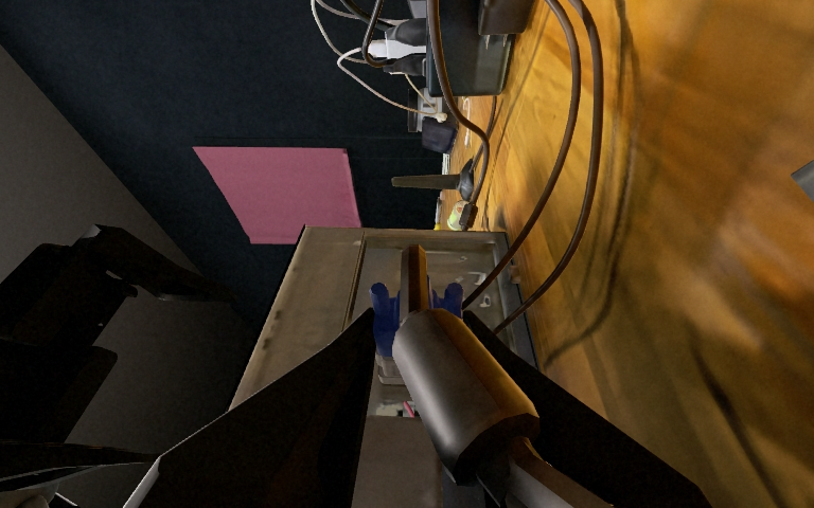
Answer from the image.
### what sideways move puts the gripper in line with the black antenna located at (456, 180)?
Right by 2.1 in

### Question for the scene: gripper goes 10 in ahead in its facing direction — is the black antenna still beyond it? (yes/no)
Yes

